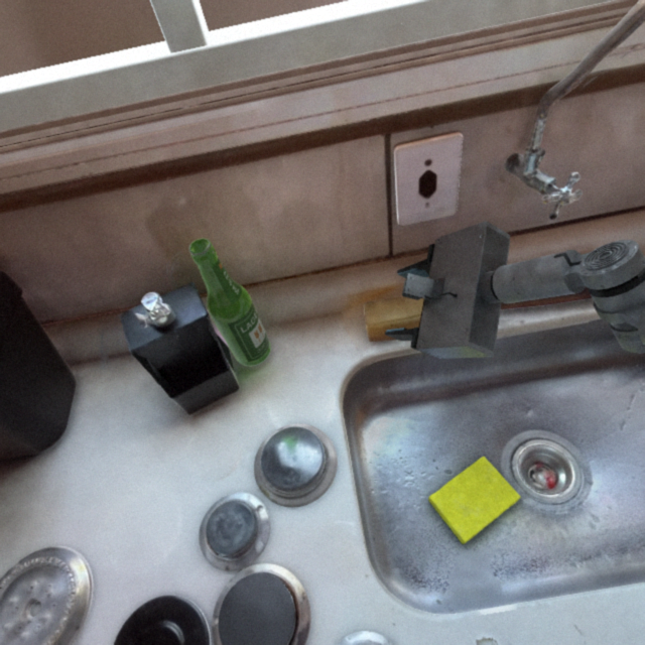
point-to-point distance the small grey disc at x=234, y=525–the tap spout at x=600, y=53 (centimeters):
60.8
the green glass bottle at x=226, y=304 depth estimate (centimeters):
58.6
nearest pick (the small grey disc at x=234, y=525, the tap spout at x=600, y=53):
tap spout
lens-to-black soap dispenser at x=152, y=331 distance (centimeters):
58.0
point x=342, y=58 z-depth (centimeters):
48.9
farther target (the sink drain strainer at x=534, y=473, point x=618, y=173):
sink drain strainer at x=534, y=473
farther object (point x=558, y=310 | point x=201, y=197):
point x=558, y=310
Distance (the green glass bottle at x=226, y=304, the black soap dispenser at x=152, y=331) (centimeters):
9.7
